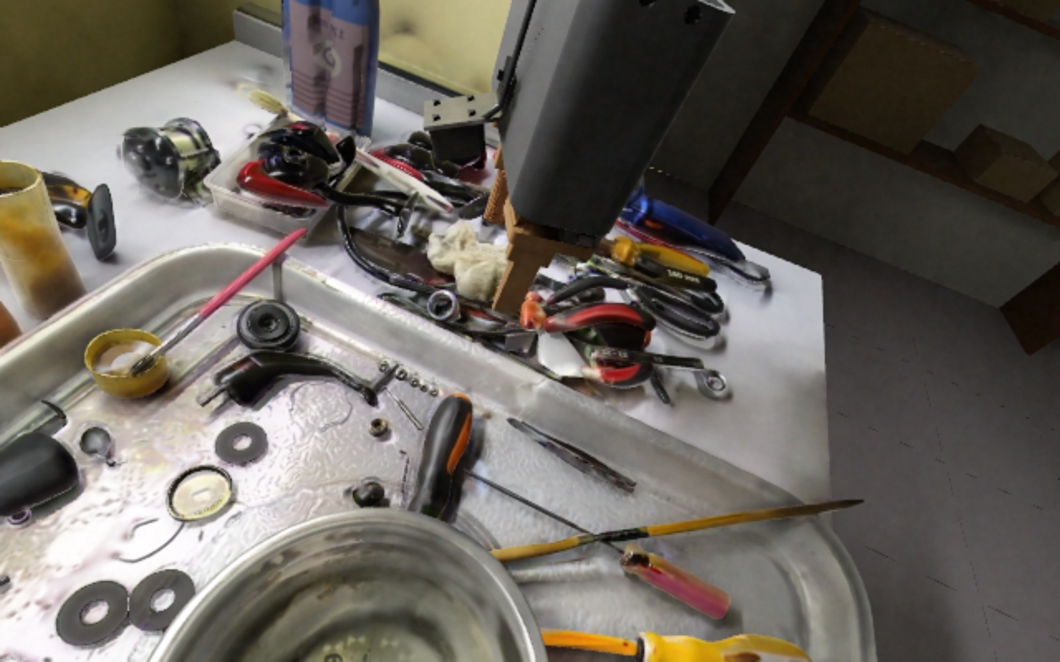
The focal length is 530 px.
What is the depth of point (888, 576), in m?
1.29
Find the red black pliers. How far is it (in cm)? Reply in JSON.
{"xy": [555, 351], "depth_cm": 36.8}
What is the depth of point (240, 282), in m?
0.31
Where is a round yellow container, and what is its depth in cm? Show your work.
Location: (103, 364)
Opposite edges: (118, 329), (134, 396)
Apparent size = √((134 − 118)² + (396 − 329)²) = 69 px
Real size ≈ 3.7 cm
Distance = focal length × real size ÷ apparent size = 530 × 3.7 ÷ 69 = 28.4 cm
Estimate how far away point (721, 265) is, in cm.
51.3
